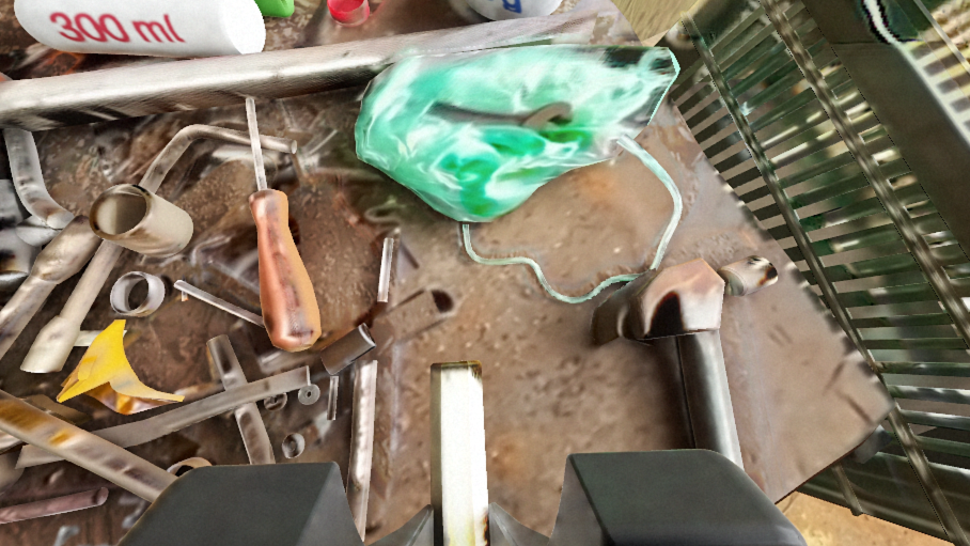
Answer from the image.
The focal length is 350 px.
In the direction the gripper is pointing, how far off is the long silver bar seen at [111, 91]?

16.3 cm

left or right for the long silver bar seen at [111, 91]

Left

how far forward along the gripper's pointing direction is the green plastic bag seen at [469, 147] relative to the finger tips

13.8 cm

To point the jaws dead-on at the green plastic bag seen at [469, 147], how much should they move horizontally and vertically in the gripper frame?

Right: 1.0 cm, then up: 13.2 cm

